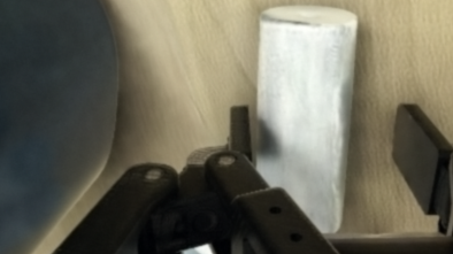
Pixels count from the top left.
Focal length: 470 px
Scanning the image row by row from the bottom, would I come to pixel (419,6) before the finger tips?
No.
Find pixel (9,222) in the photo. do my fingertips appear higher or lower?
Higher.
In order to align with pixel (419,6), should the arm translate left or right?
Right.
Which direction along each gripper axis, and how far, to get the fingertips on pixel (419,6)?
3.3 cm right / 4.2 cm up / 0.6 cm forward.
